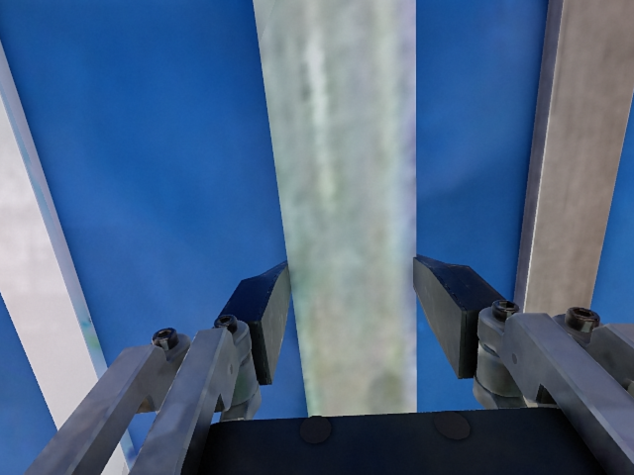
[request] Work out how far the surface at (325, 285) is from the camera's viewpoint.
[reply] The distance from the camera to the surface at (325, 285) is 0.125 m.
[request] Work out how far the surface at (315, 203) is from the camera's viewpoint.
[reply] The distance from the camera to the surface at (315, 203) is 0.115 m.
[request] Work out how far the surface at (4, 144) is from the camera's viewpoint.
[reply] The distance from the camera to the surface at (4, 144) is 0.166 m.
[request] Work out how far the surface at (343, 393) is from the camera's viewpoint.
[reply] The distance from the camera to the surface at (343, 393) is 0.141 m.
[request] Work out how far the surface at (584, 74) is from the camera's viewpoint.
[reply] The distance from the camera to the surface at (584, 74) is 0.145 m.
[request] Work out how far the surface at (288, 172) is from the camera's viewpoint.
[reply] The distance from the camera to the surface at (288, 172) is 0.112 m.
